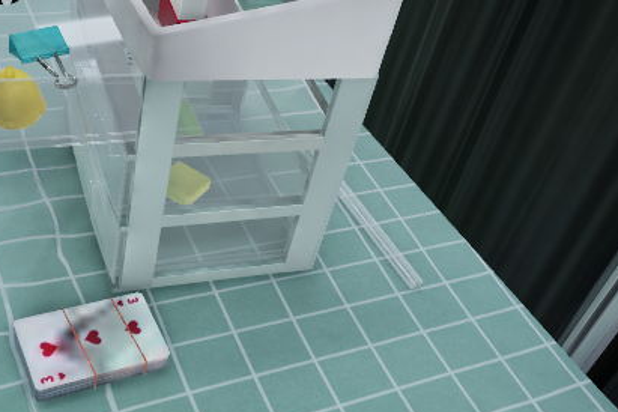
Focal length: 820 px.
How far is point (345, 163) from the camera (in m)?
0.555
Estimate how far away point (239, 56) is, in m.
0.458
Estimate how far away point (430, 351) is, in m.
0.596
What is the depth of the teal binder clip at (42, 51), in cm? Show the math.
Actual size ~ 3.7 cm
Edge pixels: (9, 51), (68, 51)
Size in pixels = 68 - 9 = 59 px
Depth = focal length * actual size / size in pixels = 820 * 3.7 / 59 = 51.4 cm
